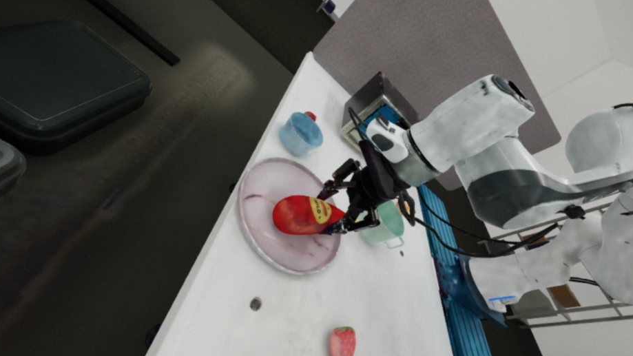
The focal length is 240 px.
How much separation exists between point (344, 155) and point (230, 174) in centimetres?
63.2

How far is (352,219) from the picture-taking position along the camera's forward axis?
46.5cm

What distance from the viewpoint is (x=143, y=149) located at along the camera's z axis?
0.963m

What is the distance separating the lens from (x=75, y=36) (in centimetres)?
84.0

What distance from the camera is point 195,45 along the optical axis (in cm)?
145.5

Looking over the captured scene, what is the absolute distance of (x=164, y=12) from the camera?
4.635 feet

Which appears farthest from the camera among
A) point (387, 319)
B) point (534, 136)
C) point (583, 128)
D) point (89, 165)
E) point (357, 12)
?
point (534, 136)

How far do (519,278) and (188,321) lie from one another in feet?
2.971

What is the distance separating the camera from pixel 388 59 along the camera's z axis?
1019mm

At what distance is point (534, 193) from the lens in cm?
28.9

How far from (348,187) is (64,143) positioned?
903mm

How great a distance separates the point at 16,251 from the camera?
0.634 metres

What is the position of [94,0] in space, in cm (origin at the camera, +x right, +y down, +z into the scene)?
(-101.4, -81.2, 110.2)

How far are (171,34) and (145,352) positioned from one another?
150.8 centimetres

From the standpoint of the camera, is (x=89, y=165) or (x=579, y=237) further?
(x=89, y=165)

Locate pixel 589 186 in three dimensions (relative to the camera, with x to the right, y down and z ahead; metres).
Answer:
(0.363, 0.012, 0.308)

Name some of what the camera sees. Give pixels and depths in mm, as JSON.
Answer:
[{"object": "blue bowl", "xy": [305, 138], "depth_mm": 706}, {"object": "red ketchup bottle", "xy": [314, 217], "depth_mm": 461}]

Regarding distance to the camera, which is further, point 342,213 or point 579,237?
point 579,237
